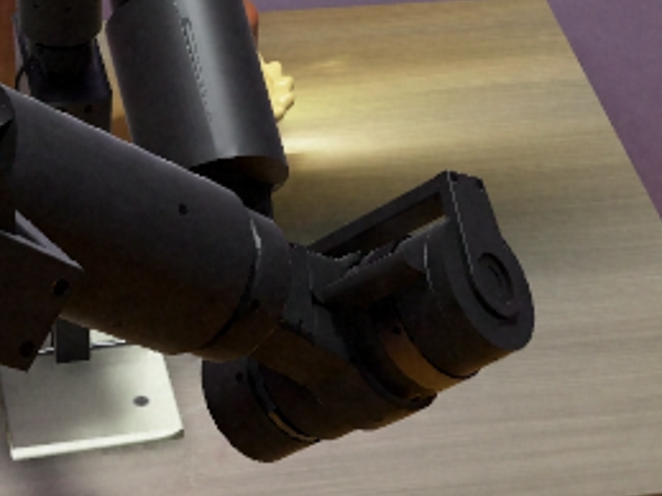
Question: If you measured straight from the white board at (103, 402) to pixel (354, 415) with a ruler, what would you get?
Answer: 39.7 cm.

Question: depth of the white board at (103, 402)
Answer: 118.2 cm.

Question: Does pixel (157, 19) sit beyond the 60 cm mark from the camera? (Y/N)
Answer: Y.

